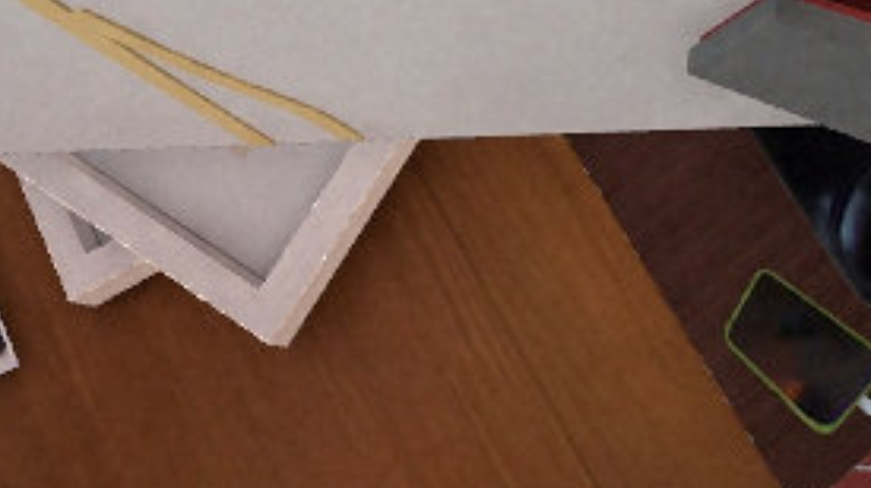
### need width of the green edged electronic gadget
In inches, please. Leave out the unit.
3

